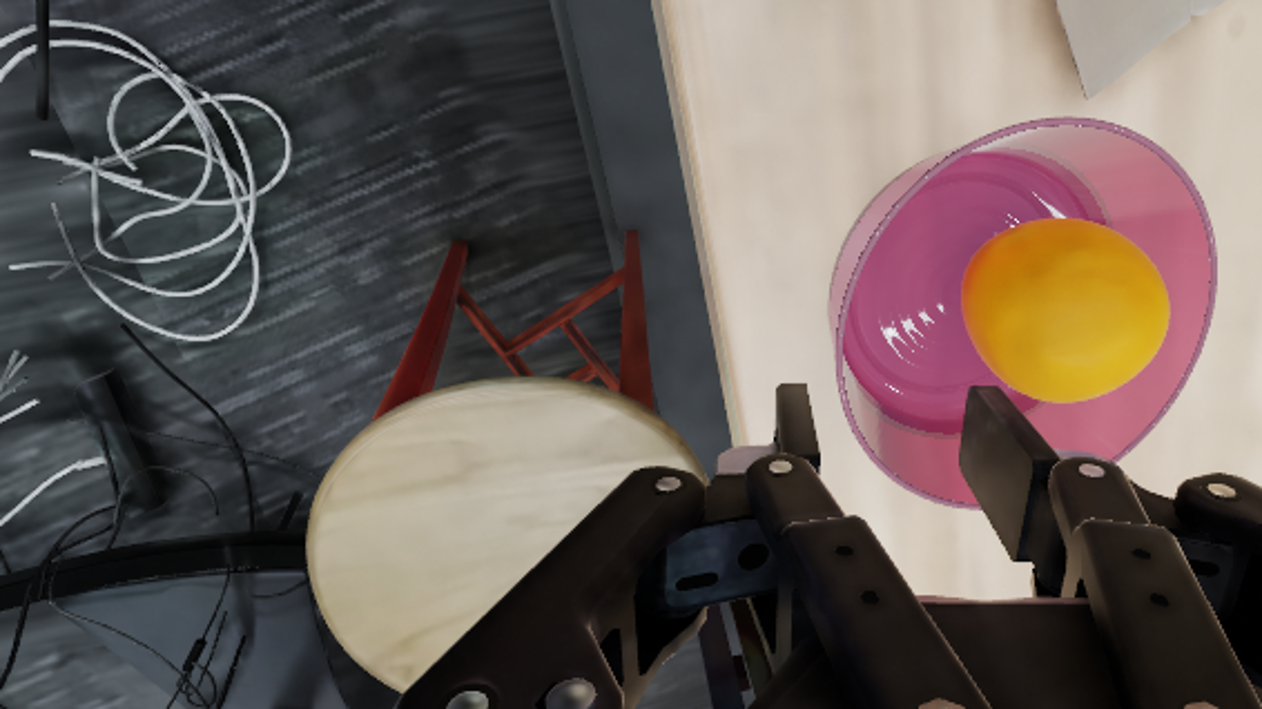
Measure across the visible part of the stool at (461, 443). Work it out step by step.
True size ≈ 39.1 cm
Endpoints: (305, 550), (646, 319)
Apparent size = √((646 − 305)² + (550 − 319)²) = 412 px
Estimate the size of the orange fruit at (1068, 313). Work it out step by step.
True size ≈ 5.6 cm
Endpoints: (1031, 220), (1100, 394)
Apparent size = √((1100 − 1031)² + (394 − 220)²) = 187 px
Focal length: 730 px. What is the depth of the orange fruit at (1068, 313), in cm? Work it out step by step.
Depth = focal length × true size ÷ apparent size = 730 × 5.6 ÷ 187 = 21.9 cm
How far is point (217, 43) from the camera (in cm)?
102.3
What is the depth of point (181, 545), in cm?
106.6
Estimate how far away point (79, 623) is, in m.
1.056
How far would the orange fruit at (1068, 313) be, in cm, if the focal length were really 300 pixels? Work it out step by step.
Depth = focal length × true size ÷ apparent size = 300 × 5.6 ÷ 187 = 9.0 cm
